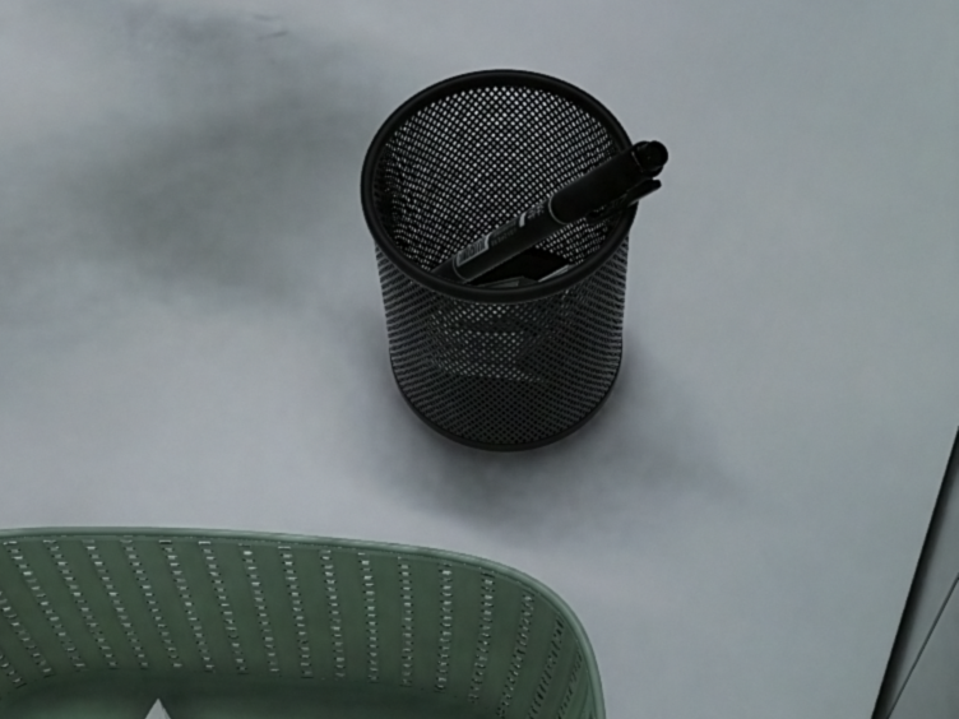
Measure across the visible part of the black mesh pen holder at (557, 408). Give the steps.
Physical span ~ 12.8 cm
Edges: (485, 70), (527, 449)
Span in pixels = sqrt((527 - 485)**2 + (449 - 70)**2) = 381 px
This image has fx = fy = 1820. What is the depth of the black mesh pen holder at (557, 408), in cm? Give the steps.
Distance = focal length * physical span / span in pixels = 1820 * 12.8 / 381 = 61.1 cm
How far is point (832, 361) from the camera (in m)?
0.614
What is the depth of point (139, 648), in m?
0.587
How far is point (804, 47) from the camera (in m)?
0.684
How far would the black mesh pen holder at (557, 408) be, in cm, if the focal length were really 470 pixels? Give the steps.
Distance = focal length * physical span / span in pixels = 470 * 12.8 / 381 = 15.8 cm
